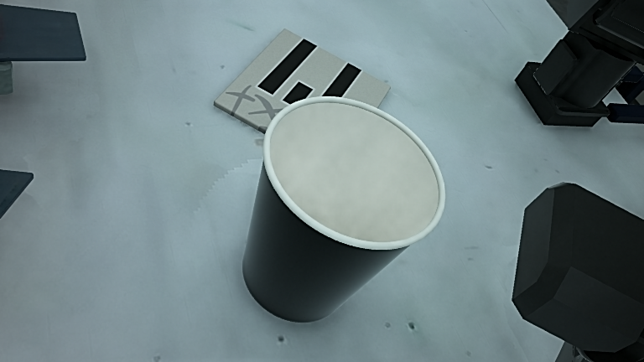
Input: Pick the farther one: the black paper cup seen at (x=309, y=251) or the point at (x=507, y=188).
Output: The point at (x=507, y=188).
Input: Give me the depth of the point at (x=389, y=295).
Output: 340 millimetres.
Input: Is the point at (x=618, y=345) at less than 98 millimetres from the camera? True or false?
Output: False.
Input: Need depth of the point at (x=643, y=346) from the camera.
Output: 215 millimetres.
